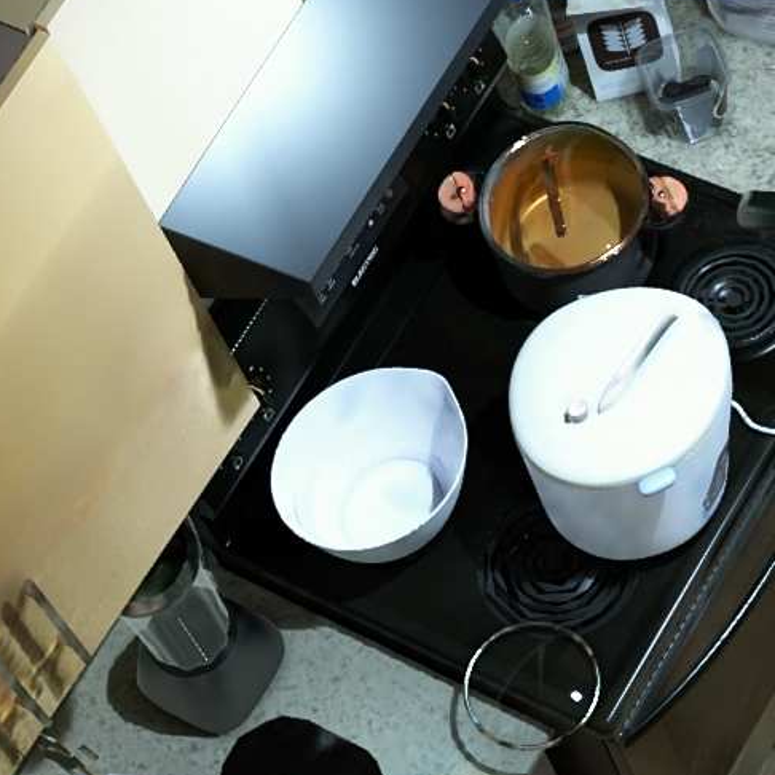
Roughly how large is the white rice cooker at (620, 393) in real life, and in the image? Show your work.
Actual size ≈ 34.5 cm
Edge pixels: (620, 288), (620, 559)
Size in pixels = 559 - 288 = 271 px
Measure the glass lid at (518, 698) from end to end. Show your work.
Actual size ≈ 17.6 cm
Edge pixels: (483, 734), (580, 637)
Size in pixels = sqrt((580 - 483)^2 + (734 - 637)^2) = 137 px
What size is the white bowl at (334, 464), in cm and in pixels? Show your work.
Actual size ≈ 25.0 cm
Edge pixels: (273, 465), (465, 465)
Size in pixels = 465 - 273 = 192 px
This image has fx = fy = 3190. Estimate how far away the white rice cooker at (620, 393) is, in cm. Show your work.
Distance = focal length * actual size / size in pixels = 3190 * 34.5 / 271 = 406.1 cm
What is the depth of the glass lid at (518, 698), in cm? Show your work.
Distance = focal length * actual size / size in pixels = 3190 * 17.6 / 137 = 409.8 cm
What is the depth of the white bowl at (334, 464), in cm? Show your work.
Distance = focal length * actual size / size in pixels = 3190 * 25.0 / 192 = 415.4 cm
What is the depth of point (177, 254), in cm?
344.8
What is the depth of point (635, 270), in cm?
422.2
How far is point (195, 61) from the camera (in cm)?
334.6
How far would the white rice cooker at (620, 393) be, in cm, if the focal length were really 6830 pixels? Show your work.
Distance = focal length * actual size / size in pixels = 6830 * 34.5 / 271 = 869.5 cm
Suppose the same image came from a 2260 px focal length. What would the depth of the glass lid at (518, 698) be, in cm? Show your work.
Distance = focal length * actual size / size in pixels = 2260 * 17.6 / 137 = 290.3 cm
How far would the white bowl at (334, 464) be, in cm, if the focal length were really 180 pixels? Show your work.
Distance = focal length * actual size / size in pixels = 180 * 25.0 / 192 = 23.4 cm
